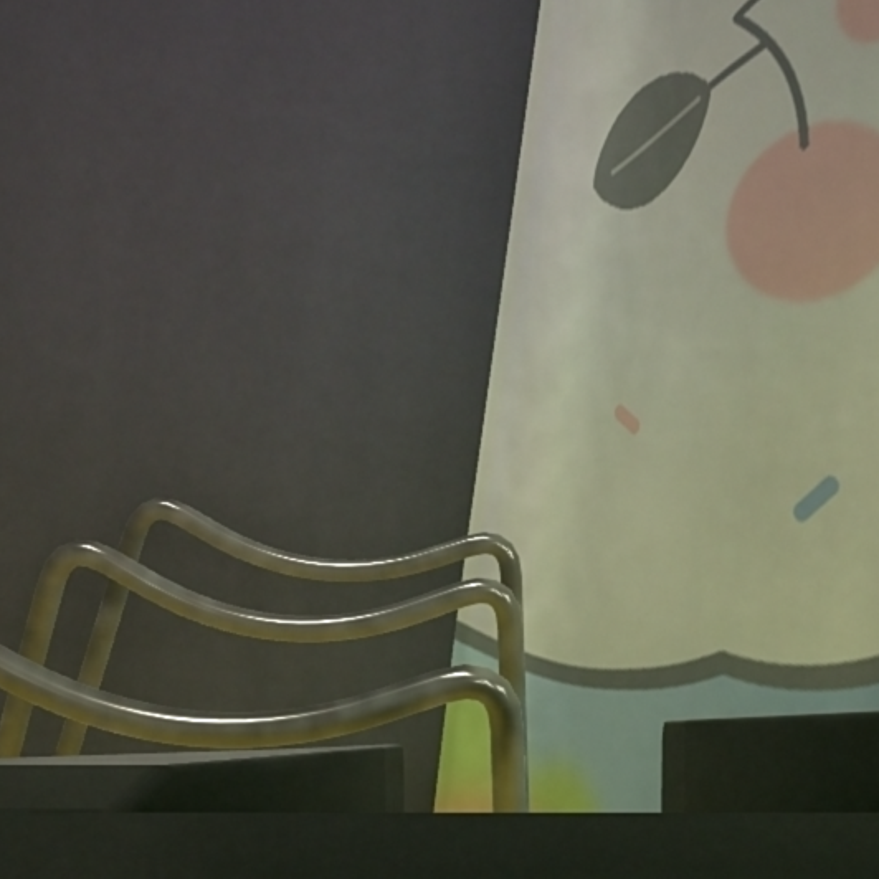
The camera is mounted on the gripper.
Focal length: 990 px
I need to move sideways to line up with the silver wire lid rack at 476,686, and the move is 7 mm left.
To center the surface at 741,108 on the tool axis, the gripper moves 58 mm right and 118 mm up.
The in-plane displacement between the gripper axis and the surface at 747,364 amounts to 57 mm right and 49 mm up.
